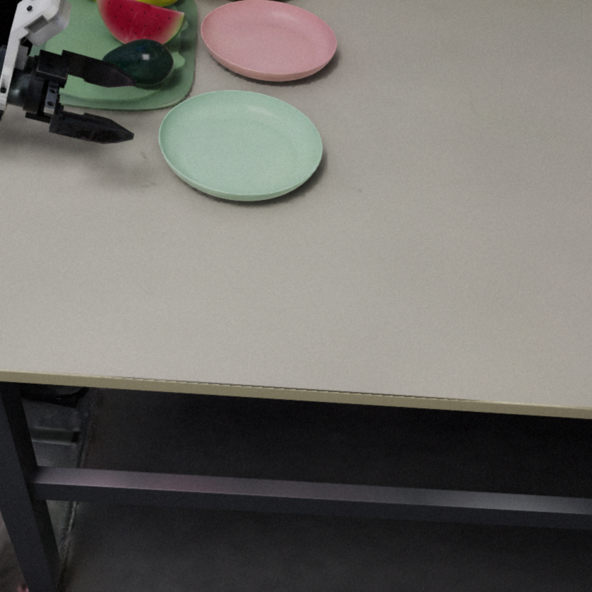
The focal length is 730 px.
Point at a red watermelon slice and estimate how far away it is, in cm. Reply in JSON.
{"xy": [150, 19], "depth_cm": 96.4}
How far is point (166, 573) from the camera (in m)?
1.25
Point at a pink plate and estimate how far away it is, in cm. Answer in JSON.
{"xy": [232, 30], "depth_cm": 105.8}
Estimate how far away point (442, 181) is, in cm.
88.5
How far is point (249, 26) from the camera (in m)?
1.07
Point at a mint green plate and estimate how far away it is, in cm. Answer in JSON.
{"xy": [240, 145], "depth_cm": 87.7}
